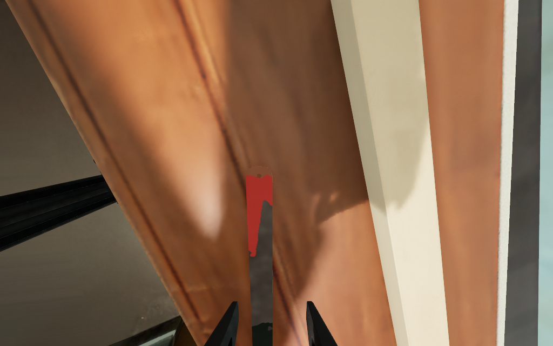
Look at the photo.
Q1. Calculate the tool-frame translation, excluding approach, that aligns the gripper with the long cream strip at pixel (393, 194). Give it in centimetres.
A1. Right 8.1 centimetres / up 6.4 centimetres

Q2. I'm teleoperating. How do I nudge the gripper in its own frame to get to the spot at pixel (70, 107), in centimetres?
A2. Left 14.9 centimetres / up 12.2 centimetres / forward 5.1 centimetres

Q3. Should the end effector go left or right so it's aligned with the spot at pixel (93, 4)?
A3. Left

